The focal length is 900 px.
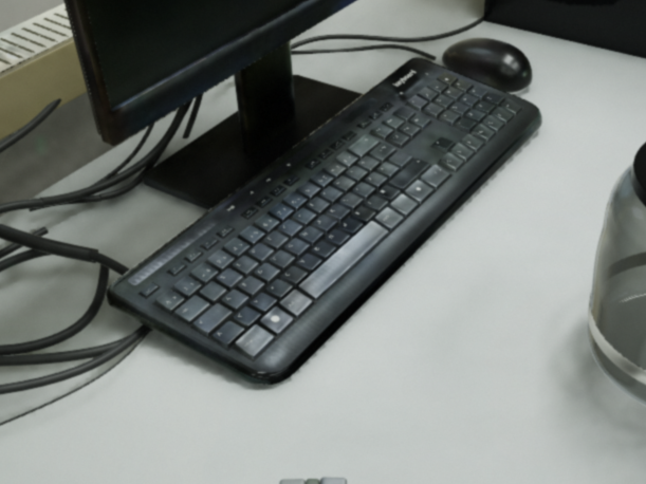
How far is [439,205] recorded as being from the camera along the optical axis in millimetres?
779

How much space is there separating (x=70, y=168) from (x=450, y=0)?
1.773 ft

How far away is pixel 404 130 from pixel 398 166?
5.4 cm

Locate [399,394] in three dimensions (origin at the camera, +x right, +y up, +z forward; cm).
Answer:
(5.3, -10.7, 62.6)

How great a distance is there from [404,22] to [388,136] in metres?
0.324

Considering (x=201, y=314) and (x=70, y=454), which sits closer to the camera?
(x=70, y=454)

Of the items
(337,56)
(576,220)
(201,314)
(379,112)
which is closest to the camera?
(201,314)

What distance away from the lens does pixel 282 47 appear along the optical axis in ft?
2.799

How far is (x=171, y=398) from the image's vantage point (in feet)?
2.079

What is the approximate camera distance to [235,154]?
2.858 ft

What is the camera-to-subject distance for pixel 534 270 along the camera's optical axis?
72.7 cm

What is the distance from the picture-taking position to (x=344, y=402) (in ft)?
2.044

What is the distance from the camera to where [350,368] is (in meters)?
0.649

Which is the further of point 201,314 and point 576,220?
point 576,220

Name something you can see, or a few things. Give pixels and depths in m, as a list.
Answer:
- desk cable [135, 169]: 0.849 m
- black keyboard [413, 160]: 0.823 m

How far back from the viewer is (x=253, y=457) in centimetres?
58.9

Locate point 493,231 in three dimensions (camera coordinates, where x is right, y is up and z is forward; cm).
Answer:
(14.7, 0.9, 77.0)

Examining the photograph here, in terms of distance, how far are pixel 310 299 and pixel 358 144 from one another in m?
0.204
